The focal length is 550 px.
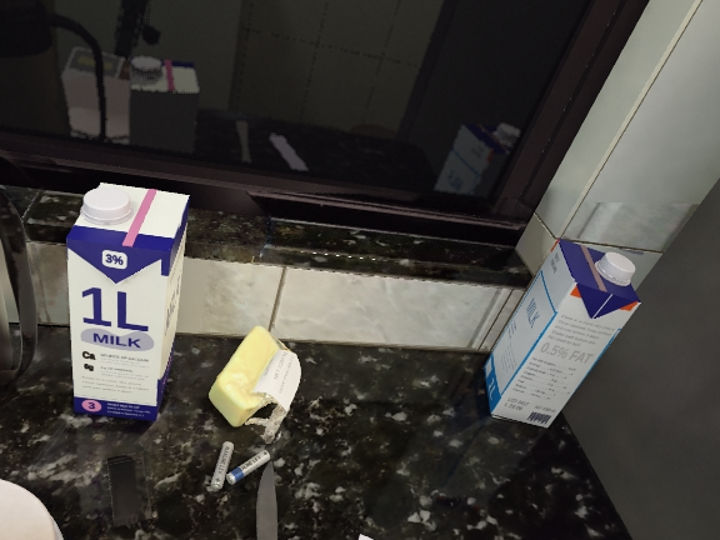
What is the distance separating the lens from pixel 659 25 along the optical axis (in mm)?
515

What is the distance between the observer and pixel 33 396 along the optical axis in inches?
19.84

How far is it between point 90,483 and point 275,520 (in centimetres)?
15.8

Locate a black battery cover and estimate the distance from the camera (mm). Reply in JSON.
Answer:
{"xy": [126, 491], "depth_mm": 459}

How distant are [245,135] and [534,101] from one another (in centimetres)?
30.5

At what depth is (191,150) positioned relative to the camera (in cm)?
55.7

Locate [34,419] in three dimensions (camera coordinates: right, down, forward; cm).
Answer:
(-29.2, 13.4, 48.7)

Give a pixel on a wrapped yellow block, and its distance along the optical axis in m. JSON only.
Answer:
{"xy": [266, 373], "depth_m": 0.532}

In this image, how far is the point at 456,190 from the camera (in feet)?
2.13

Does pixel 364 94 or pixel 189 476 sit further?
pixel 364 94

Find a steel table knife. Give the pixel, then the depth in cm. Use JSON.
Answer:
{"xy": [268, 498], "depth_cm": 48.9}

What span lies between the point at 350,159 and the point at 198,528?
0.38 meters

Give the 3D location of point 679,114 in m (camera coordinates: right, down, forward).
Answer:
(0.311, -0.152, 0.551)

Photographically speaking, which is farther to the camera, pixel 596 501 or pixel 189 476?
pixel 596 501

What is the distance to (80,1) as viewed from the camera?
0.45 meters

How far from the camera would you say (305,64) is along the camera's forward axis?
52.2cm

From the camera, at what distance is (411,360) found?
682 millimetres

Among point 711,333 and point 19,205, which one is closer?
point 19,205

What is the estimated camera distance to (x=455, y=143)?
608mm

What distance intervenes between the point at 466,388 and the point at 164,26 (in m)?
0.50
